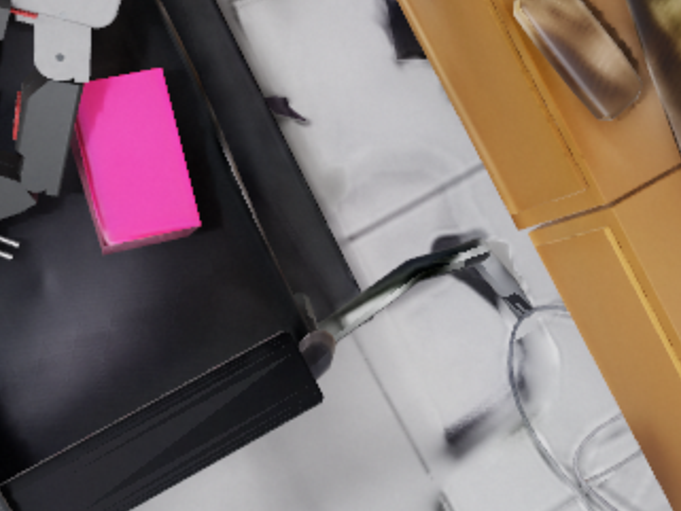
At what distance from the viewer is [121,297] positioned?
134.1 centimetres

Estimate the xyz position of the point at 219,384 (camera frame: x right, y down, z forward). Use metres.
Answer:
(-0.082, 0.088, 1.186)

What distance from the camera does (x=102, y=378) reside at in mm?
1333

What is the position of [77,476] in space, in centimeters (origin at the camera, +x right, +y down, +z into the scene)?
(-17.3, 14.6, 116.4)

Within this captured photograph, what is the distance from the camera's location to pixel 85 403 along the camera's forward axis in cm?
132.9

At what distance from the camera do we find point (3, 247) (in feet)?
4.362

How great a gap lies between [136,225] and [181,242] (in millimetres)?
89

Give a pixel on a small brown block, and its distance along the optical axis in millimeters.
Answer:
(597, 79), 1119 millimeters

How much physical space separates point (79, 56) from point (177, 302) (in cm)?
24.5

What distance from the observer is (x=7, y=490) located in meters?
1.155

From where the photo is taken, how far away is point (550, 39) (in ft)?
3.656

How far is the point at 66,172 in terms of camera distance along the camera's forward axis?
134.4 centimetres

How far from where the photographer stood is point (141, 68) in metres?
1.368

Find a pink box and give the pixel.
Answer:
[141,145]

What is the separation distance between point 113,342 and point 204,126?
0.187m
